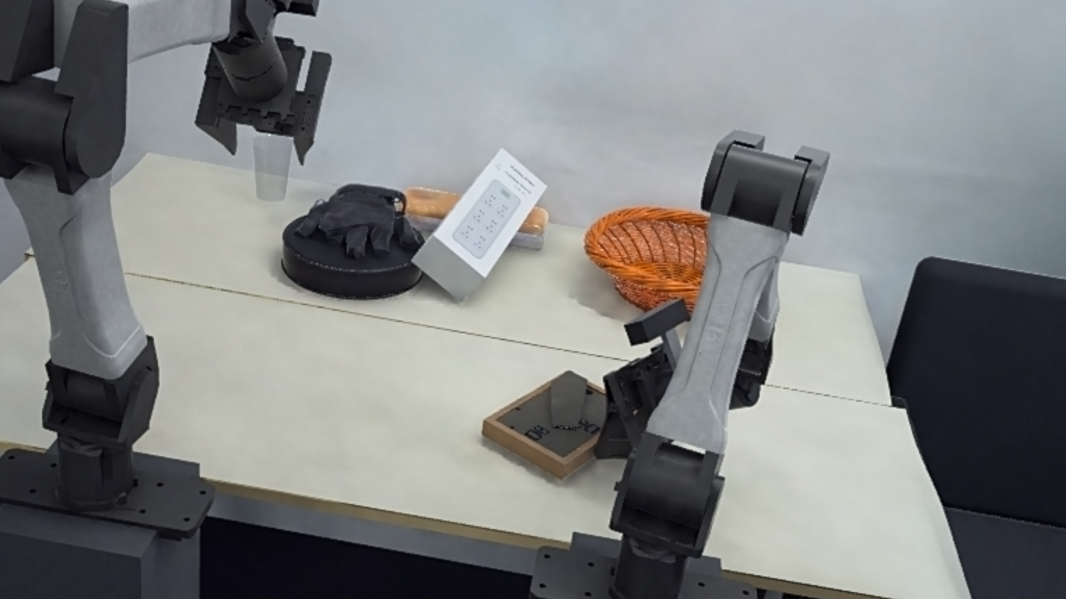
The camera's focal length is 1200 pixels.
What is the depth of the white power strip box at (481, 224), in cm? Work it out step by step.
True span ≈ 9.7 cm
Opposite edges: (455, 204), (507, 245)
Span in the image = √((507 - 455)² + (245 - 204)²) = 66 px
Depth = focal length · true span / span in the image = 1200 · 9.7 / 66 = 176.4 cm
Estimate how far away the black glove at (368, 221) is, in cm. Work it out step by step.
True span ≈ 14.9 cm
Opposite edges: (304, 221), (408, 221)
Span in the image = 408 - 304 = 104 px
Depth = focal length · true span / span in the image = 1200 · 14.9 / 104 = 171.9 cm
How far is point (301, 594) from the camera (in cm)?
224.4
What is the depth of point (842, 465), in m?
1.48
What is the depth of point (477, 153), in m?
1.98
